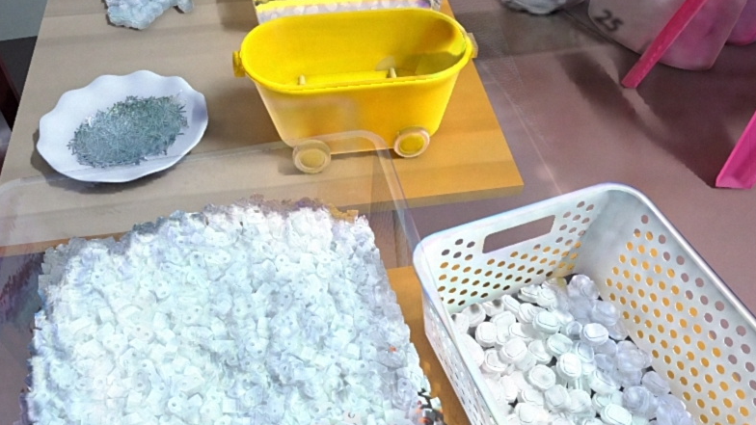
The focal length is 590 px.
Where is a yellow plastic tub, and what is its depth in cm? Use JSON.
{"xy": [315, 54], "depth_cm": 69.5}
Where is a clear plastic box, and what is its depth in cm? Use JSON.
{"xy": [345, 182], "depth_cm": 52.2}
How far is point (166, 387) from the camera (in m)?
0.416
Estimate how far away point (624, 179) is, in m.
1.359
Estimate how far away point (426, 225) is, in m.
1.274
